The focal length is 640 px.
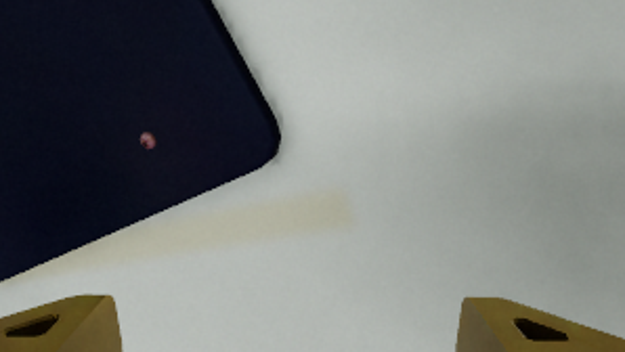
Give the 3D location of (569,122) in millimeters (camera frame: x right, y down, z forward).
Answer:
(73, -16, 182)

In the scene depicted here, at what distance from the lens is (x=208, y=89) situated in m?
0.218

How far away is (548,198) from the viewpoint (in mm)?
194

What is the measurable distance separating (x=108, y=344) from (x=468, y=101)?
0.131 meters

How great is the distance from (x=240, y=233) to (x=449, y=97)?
0.099 meters

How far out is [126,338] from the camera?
29.8cm

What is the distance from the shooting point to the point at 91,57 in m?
0.234

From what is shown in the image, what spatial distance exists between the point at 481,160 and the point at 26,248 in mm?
207

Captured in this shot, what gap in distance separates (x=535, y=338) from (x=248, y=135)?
0.482ft

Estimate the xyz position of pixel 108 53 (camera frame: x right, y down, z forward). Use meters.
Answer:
(-0.075, -0.045, 0.230)

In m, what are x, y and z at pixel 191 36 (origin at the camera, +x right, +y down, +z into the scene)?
(-0.041, -0.047, 0.212)

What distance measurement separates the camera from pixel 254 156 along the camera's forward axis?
222mm

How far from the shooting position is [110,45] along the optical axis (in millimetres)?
228

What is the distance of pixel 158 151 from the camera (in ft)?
0.782

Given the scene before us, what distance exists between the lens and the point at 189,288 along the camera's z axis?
26.9 cm

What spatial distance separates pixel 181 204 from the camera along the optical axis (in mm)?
253

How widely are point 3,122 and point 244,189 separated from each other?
0.367 ft
